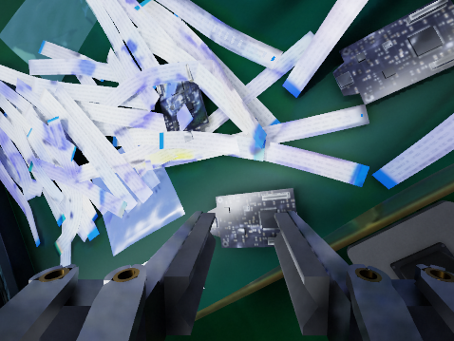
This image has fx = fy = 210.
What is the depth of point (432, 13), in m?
0.13
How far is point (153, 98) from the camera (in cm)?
18.7
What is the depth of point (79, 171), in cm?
22.3
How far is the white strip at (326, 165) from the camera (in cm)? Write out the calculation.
Physical size ≈ 7.2 cm
Opposite edges: (265, 149), (365, 176)
Apparent size = √((365 − 265)² + (176 − 149)²) = 104 px
Distance = focal length × physical size / apparent size = 210 × 7.2 / 104 = 14.5 cm
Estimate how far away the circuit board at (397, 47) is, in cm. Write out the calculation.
Physical size ≈ 4.1 cm
Opposite edges: (386, 25), (416, 82)
Apparent size = √((416 − 386)² + (82 − 25)²) = 64 px
Distance = focal length × physical size / apparent size = 210 × 4.1 / 64 = 13.5 cm
